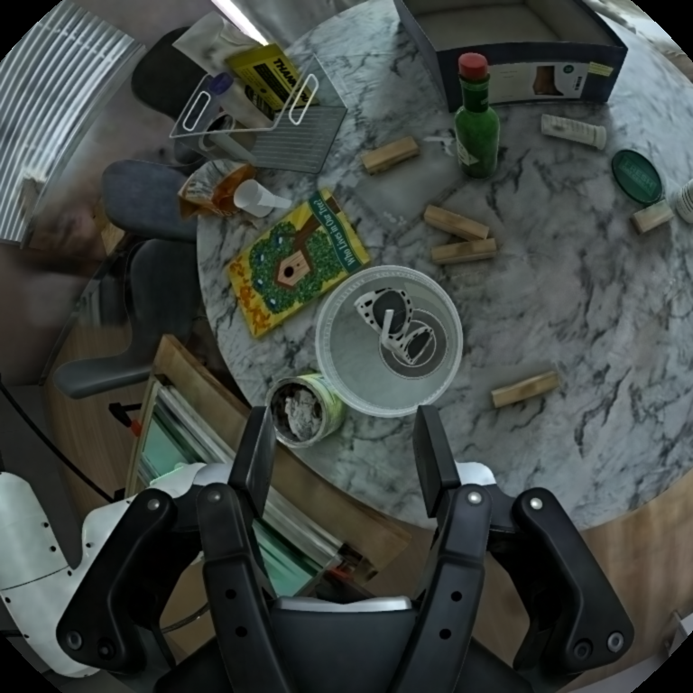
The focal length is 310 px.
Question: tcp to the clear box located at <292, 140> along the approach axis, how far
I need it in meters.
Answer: That'd be 0.316 m.

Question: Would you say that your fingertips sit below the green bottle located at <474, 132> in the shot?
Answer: Yes.

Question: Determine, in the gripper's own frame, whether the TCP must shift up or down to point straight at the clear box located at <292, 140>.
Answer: Move up.

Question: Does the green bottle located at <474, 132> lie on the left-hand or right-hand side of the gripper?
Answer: It's right for the green bottle located at <474, 132>.

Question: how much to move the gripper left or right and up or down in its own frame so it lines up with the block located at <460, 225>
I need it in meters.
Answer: It's 0.127 m right and 0.046 m up.

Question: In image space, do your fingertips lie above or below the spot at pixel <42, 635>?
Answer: The fingertips appear above the spot at pixel <42, 635> in the 2D image.

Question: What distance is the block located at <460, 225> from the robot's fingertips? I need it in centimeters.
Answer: Approximately 27.9 cm.

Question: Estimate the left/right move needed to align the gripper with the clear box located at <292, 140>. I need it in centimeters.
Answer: 6.6 cm left, more or less.

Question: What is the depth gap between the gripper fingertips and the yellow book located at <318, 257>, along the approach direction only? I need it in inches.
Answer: Still 12.0 in.

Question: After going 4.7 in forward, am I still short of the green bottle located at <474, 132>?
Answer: Yes

